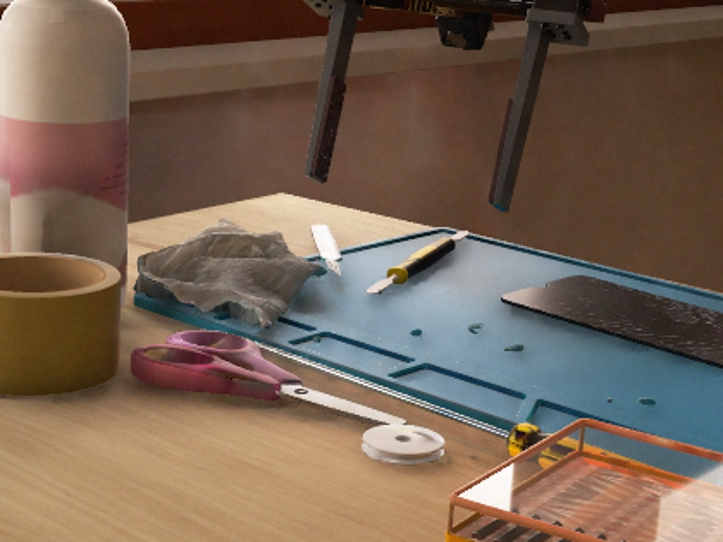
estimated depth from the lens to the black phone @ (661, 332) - 0.74 meters
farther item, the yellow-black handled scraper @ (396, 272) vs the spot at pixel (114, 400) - the yellow-black handled scraper @ (396, 272)
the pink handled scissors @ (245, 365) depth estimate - 0.65 meters
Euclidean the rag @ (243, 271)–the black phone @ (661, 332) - 0.20 meters
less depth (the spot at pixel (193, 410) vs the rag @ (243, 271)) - the spot at pixel (193, 410)
